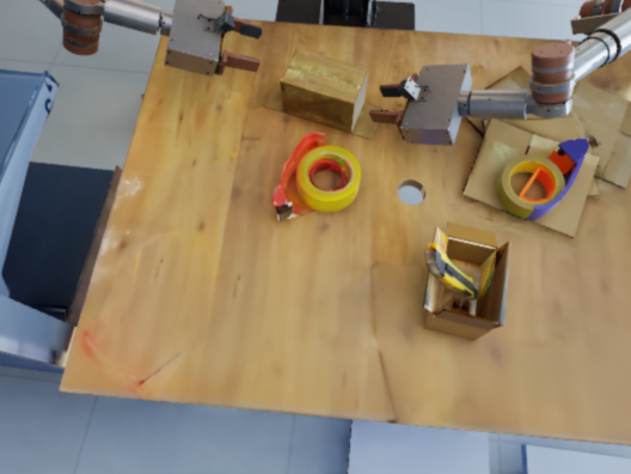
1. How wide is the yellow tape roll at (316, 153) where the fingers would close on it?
About 4.3 inches.
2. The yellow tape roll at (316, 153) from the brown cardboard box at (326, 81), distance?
About 5.2 inches.
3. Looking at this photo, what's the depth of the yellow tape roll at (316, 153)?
About 34.3 inches.
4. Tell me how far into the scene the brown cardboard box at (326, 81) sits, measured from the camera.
About 34.5 inches.
